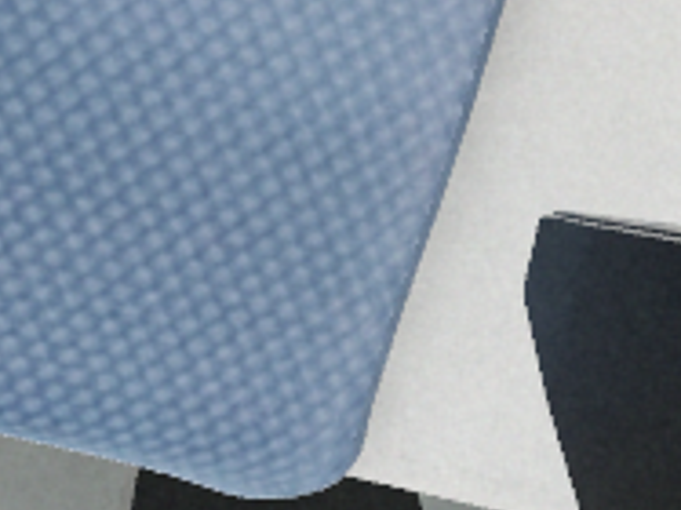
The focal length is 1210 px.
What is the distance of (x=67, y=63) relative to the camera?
0.253 meters

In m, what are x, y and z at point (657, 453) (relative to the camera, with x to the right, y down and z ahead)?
(0.023, 0.014, 0.091)

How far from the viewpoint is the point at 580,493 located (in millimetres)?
110

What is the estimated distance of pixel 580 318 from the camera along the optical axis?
10.6 cm

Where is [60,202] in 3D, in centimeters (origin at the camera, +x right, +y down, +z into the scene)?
(-6.2, -1.2, 26.2)

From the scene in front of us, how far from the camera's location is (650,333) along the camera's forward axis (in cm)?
9.1

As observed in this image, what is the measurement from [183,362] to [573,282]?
178 millimetres

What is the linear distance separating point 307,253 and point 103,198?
0.154ft

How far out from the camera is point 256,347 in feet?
0.906

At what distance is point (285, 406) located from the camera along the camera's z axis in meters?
0.281

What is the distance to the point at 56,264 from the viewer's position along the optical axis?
267 mm

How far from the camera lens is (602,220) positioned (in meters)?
0.103

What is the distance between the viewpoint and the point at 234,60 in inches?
10.08

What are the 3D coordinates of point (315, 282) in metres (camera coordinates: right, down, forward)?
(-0.006, 0.006, 0.272)
